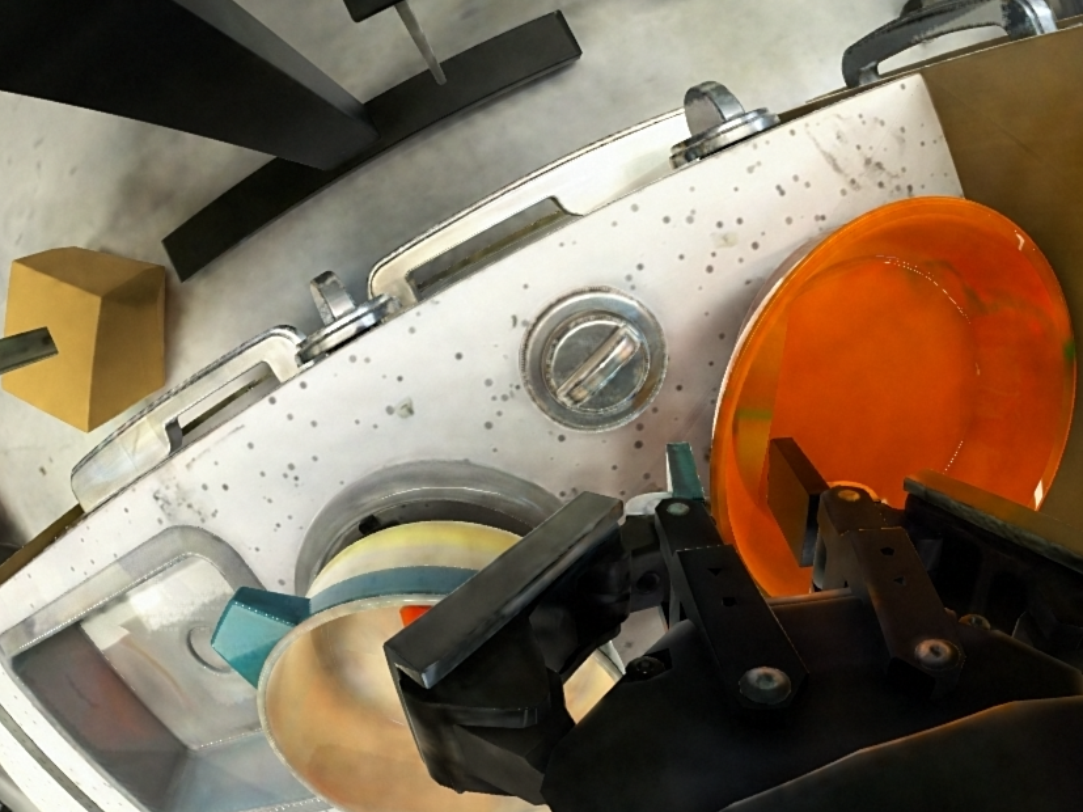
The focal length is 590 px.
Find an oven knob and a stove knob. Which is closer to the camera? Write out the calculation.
Oven knob: pixel (702, 122), depth ≈ 24.9 cm
Stove knob: pixel (606, 354), depth ≈ 19.4 cm
Compare the depths: 19.4 < 24.9
Closer to the camera: stove knob
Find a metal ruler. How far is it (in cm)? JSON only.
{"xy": [98, 811], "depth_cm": 24.2}
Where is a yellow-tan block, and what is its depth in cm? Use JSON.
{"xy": [110, 360], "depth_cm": 55.6}
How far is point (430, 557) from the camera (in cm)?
16.5
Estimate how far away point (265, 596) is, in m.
0.146
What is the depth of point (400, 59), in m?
0.662
